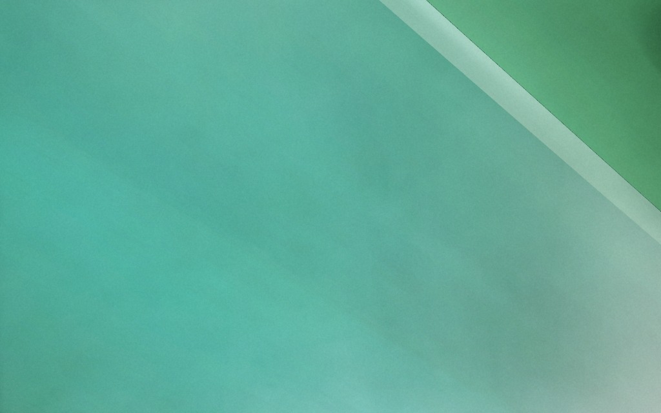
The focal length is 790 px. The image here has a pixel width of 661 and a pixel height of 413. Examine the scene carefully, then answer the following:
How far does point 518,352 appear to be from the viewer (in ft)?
0.720

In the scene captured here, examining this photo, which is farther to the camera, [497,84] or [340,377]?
[340,377]

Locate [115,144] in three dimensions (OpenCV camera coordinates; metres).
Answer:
(-0.047, -0.014, 0.172)

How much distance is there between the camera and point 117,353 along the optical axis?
218 mm

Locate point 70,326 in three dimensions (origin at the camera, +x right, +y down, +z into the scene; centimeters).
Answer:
(-6.9, 3.2, 21.0)

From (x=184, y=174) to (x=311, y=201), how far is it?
1.16 inches

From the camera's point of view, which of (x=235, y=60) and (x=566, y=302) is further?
(x=566, y=302)

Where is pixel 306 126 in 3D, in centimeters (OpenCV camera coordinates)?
(-0.5, -1.7, 16.9)

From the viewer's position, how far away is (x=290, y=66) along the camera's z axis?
0.524ft

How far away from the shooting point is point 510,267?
0.198 meters

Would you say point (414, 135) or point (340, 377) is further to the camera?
point (340, 377)

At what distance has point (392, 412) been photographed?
23.7 centimetres

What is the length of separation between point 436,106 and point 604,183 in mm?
46

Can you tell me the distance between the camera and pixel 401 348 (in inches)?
8.57

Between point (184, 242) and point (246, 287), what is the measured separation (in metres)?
0.021

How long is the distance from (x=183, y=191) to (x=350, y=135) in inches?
1.61

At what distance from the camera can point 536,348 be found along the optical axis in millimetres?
218

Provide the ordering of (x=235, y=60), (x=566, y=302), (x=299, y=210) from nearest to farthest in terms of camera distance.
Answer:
1. (x=235, y=60)
2. (x=299, y=210)
3. (x=566, y=302)

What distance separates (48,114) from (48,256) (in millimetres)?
43

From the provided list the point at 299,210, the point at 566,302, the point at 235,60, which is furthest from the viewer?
the point at 566,302

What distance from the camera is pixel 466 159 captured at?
6.92 inches

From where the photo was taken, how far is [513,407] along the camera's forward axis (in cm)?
23.6

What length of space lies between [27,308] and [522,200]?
129 millimetres
